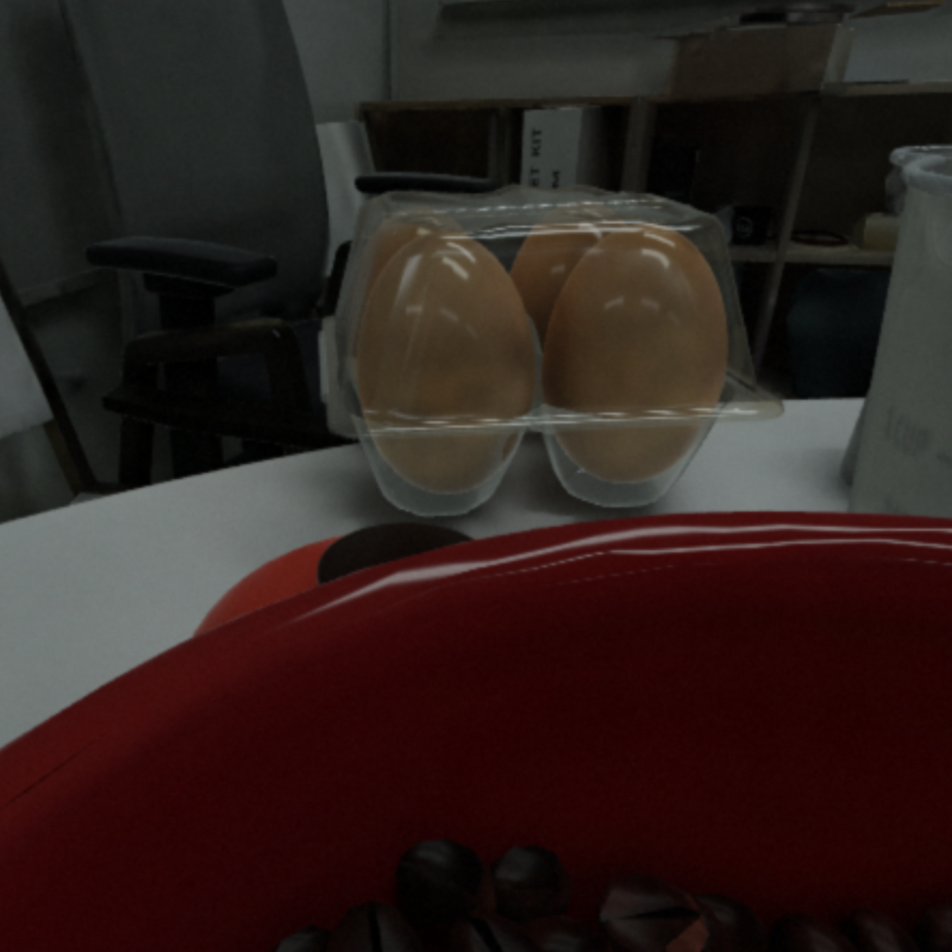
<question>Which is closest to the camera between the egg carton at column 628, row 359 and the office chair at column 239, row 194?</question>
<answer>egg carton</answer>
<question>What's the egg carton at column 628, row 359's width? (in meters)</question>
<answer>0.108</answer>
